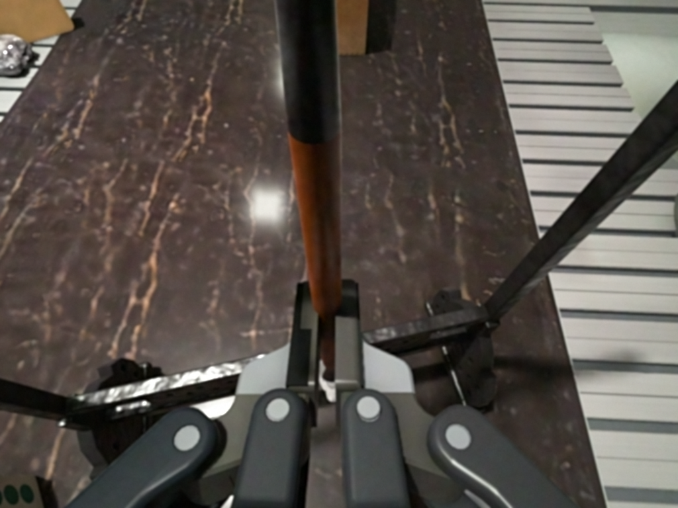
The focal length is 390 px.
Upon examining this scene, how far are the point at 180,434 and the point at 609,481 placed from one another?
1.058 feet

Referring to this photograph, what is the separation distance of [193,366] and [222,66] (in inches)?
15.10

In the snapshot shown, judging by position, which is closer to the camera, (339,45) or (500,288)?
(500,288)

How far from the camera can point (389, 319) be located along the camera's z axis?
33.4 cm

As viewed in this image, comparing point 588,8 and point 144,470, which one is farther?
point 588,8

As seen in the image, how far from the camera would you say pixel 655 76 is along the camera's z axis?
0.558 meters

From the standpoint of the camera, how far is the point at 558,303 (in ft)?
1.122

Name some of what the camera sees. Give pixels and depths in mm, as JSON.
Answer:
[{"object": "black rack", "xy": [465, 340], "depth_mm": 261}, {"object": "brush", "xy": [309, 58], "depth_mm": 42}]

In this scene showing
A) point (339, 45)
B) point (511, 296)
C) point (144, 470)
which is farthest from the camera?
point (339, 45)

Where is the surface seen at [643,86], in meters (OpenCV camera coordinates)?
(0.428, -0.235, 0.547)

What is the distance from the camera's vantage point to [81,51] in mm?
516

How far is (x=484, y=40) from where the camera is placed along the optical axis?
53.1 centimetres

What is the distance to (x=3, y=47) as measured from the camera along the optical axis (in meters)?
0.483

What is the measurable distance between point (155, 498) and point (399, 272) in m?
0.298

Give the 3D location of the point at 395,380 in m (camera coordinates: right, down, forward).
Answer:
(0.014, 0.031, 0.095)

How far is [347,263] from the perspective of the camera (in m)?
0.361

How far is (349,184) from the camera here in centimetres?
40.7

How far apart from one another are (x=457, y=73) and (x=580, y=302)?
31.9 centimetres
